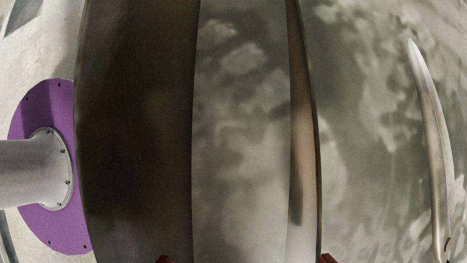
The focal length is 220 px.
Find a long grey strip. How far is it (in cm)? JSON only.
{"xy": [235, 209], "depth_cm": 11.2}
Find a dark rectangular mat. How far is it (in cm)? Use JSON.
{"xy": [17, 18], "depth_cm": 86.6}
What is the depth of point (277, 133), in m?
0.12
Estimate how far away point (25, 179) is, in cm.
33.1
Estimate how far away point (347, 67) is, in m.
0.12
